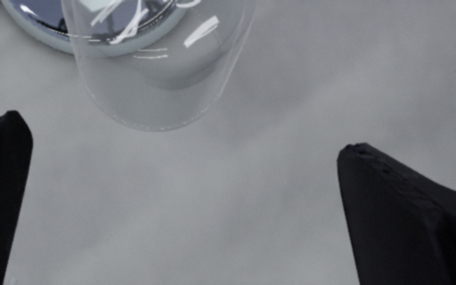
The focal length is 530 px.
remaining TCP advance to the spot at [52, 165] = 4.5 inches
jaw tip to the spot at [308, 128] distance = 10.9 inches
fingertips to the spot at [257, 166] along approach axis = 4.9 inches
